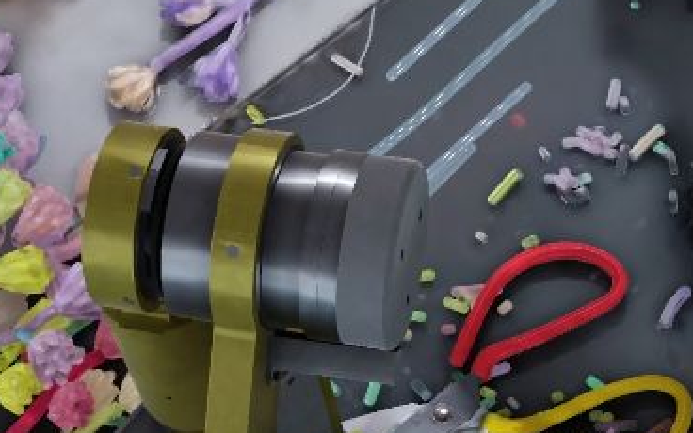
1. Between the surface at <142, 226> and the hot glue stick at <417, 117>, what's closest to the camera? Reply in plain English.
I'd say the surface at <142, 226>.
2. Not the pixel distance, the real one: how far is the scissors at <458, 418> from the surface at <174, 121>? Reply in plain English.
Roughly 0.27 metres.
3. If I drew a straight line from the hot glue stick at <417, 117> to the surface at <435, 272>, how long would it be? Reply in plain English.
Roughly 0.09 metres in a straight line.
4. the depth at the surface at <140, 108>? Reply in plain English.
Roughly 1.32 metres.
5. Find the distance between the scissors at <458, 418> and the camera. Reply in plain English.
I'd estimate 1.21 metres.
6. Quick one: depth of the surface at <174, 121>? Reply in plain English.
The surface at <174, 121> sits about 1.33 metres away.
